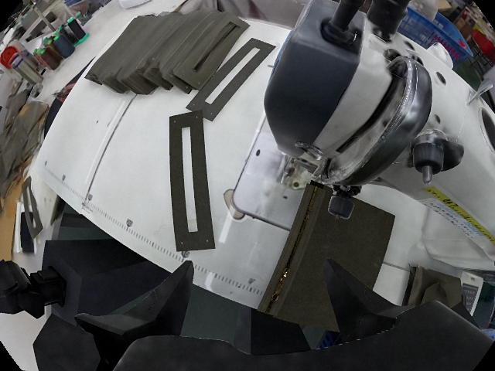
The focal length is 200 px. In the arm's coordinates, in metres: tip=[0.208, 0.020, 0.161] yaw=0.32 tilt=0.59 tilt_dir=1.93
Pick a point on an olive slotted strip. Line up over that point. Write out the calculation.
Olive slotted strip: at (186, 243)
Where the gripper would land: (256, 246)
Gap right in the picture: about -0.093 m
Gap up in the picture: about 0.001 m
Picture right, in the arm's axes = (cos(yaw), sin(yaw)) = (cos(0.32), sin(0.32)) = (0.949, 0.315)
Picture up, in the arm's axes = (-sin(yaw), cos(yaw)) = (-0.315, 0.949)
Move = gap right * picture right + gap up * picture up = -0.093 * (0.949, 0.315) + 0.001 * (-0.315, 0.949) = (-0.089, -0.028) m
New position = tip + move = (0.208, 0.020) + (-0.089, -0.028) = (0.119, -0.008) m
Length of the move = sqrt((-0.089)^2 + (-0.028)^2) = 0.093 m
Lined up already (within 0.02 m)? 0.093 >= 0.02, so no
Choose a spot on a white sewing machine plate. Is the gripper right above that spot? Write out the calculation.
White sewing machine plate: at (272, 161)
Where the gripper would land: (256, 246)
Gap right in the picture: about 0.023 m
Gap up in the picture: about 0.115 m
Picture right, in the arm's axes = (cos(yaw), sin(yaw)) = (cos(0.32), sin(0.32)) = (0.949, 0.315)
Picture up, in the arm's axes = (-sin(yaw), cos(yaw)) = (-0.315, 0.949)
Move = gap right * picture right + gap up * picture up = 0.023 * (0.949, 0.315) + 0.115 * (-0.315, 0.949) = (-0.014, 0.116) m
New position = tip + move = (0.208, 0.020) + (-0.014, 0.116) = (0.194, 0.136) m
Length of the move = sqrt((-0.014)^2 + 0.116^2) = 0.117 m
Lined up (within 0.02 m)? 0.117 >= 0.02, so no
